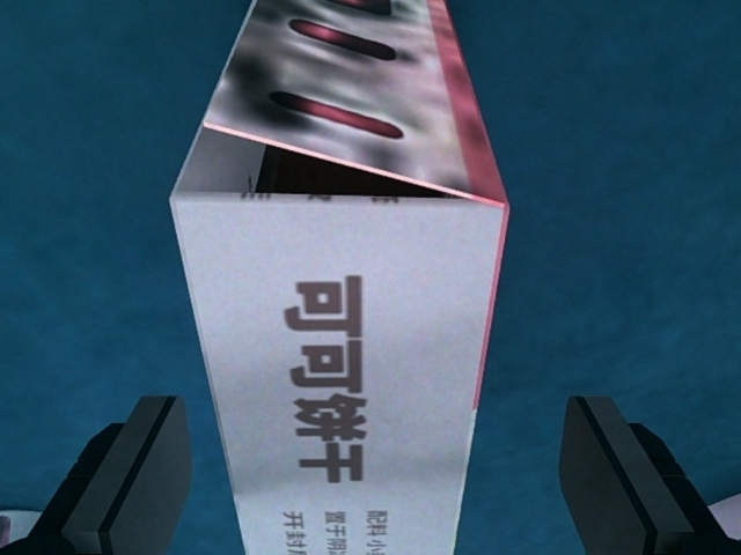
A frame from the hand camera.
**Question:** Figure out the distance from the fingertips to pixel (367,43). I need it in centimeters.
**Answer:** Estimated at 7cm.

**Question:** How far is pixel (462,60) from where the fingertips are in centimeters?
**Answer:** About 7cm from pixel (462,60).

**Question:** How far off are the gripper fingertips from pixel (395,54) in centimeters?
**Answer:** Something like 7cm.

